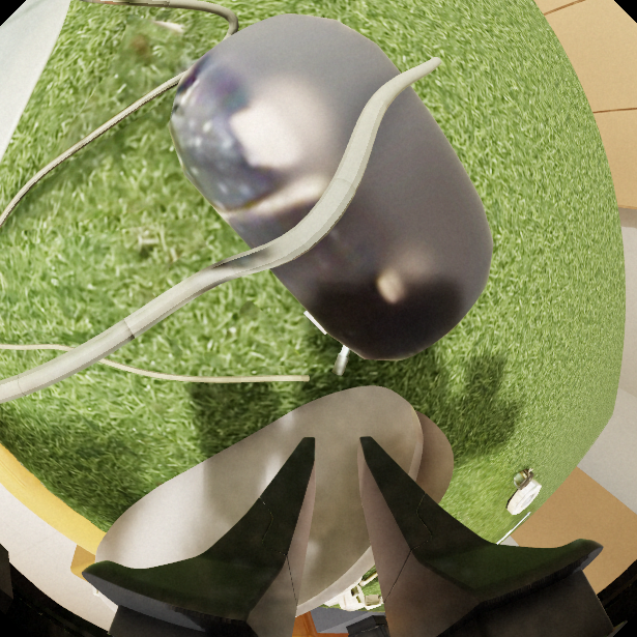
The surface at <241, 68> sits 3 inches from the camera.
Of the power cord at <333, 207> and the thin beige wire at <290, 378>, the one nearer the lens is the power cord.
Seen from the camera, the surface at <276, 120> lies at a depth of 3 inches.
